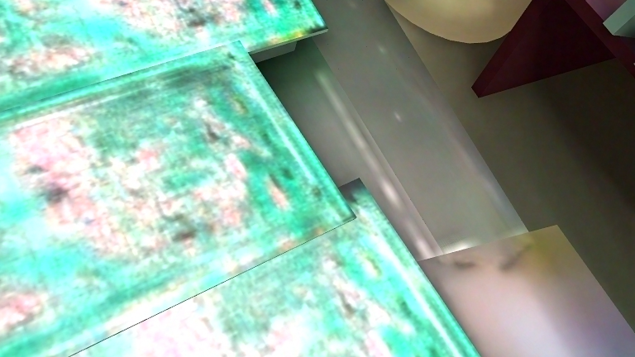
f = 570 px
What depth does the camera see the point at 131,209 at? approx. 13.2 centimetres
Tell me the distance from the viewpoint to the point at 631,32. approx. 14.0 centimetres
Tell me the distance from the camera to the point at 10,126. approx. 13.7 centimetres
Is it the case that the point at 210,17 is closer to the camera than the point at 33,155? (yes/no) no
